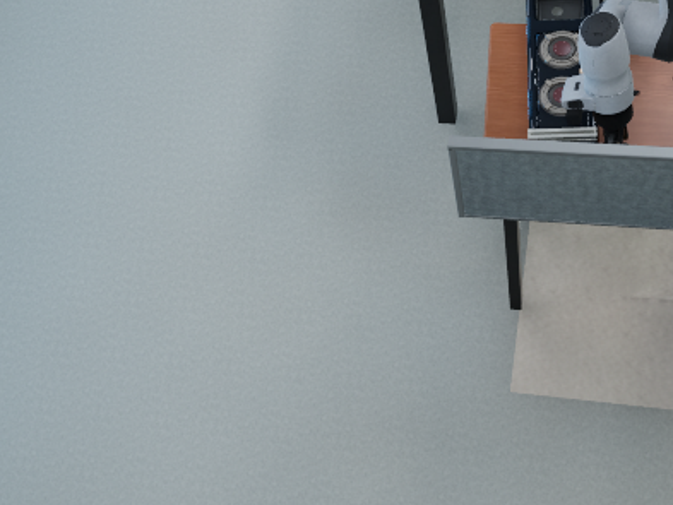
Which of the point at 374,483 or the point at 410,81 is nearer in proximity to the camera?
the point at 374,483

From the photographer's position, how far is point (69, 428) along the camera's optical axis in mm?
3019

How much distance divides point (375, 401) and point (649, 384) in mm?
682

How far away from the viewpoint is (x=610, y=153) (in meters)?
2.02

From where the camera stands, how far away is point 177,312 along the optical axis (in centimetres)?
310.8

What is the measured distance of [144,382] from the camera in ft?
9.97

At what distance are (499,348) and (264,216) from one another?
2.462ft

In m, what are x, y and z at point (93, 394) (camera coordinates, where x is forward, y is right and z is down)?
(3.048, -0.633, 0.371)

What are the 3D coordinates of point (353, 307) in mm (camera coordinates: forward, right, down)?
(3030, 45, 144)

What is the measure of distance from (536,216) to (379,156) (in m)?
0.98

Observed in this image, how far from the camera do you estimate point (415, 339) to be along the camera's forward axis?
2963mm

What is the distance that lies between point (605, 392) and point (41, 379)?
146.5 cm

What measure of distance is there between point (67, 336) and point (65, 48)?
3.088 ft

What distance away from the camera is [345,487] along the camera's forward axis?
2.83m

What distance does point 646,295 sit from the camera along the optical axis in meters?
2.91

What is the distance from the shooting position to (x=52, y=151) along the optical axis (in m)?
3.39

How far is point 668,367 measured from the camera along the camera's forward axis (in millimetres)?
2820

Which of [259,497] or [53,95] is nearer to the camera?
[259,497]

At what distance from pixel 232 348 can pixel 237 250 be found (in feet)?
0.92

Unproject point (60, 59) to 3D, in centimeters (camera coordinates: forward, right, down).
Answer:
(352.8, -83.0, -58.4)
